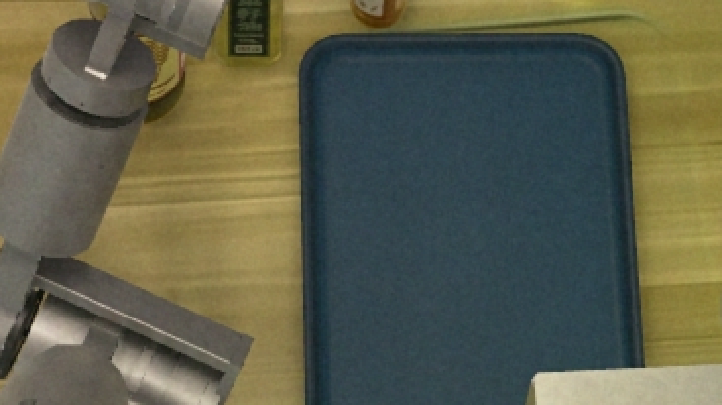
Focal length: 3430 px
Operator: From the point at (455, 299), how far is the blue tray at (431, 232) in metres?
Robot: 0.05 m
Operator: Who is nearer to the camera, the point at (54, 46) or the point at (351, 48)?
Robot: the point at (54, 46)
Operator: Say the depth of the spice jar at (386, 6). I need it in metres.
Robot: 2.26 m
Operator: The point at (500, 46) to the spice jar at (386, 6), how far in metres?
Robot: 0.08 m
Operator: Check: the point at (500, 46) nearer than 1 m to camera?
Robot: no
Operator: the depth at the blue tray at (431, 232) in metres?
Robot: 2.22 m
